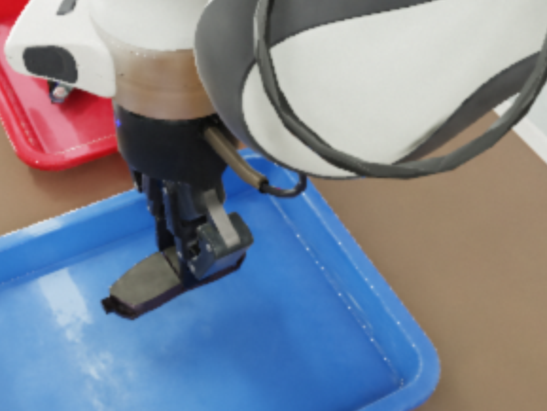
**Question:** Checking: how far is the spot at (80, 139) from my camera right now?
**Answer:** 73.9cm

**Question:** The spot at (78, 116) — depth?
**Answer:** 75.7cm

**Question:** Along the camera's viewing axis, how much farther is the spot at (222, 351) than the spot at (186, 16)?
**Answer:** 23.6cm

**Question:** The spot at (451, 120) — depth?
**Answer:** 28.9cm

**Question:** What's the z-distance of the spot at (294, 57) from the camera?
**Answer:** 27.0cm

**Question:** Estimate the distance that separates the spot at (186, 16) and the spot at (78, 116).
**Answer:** 40.6cm

